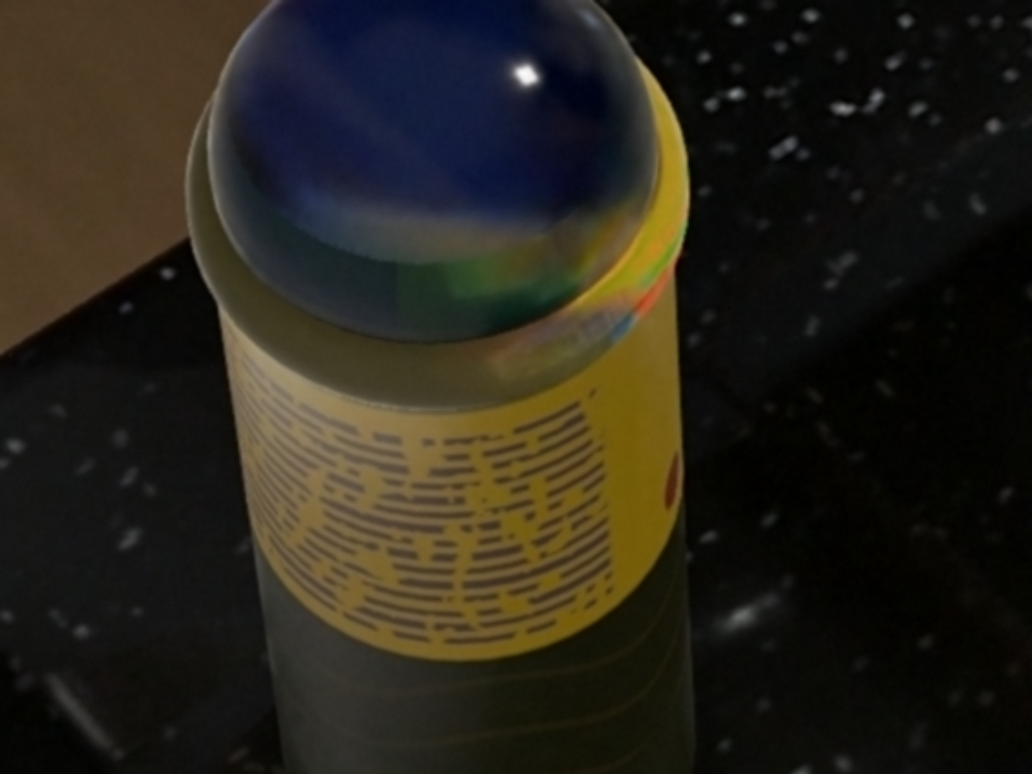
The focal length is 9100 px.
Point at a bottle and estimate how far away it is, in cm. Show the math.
Location: (512, 577)
Edges: (250, 516), (682, 480)
Apparent span = √((682 - 250)² + (516 - 480)²) = 433 px
Actual span ≈ 6.5 cm
Depth = focal length × actual span / apparent span = 9100 × 6.5 / 433 = 136.6 cm
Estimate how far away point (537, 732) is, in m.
1.402
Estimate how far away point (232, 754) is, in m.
1.468
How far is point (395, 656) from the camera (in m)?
1.381
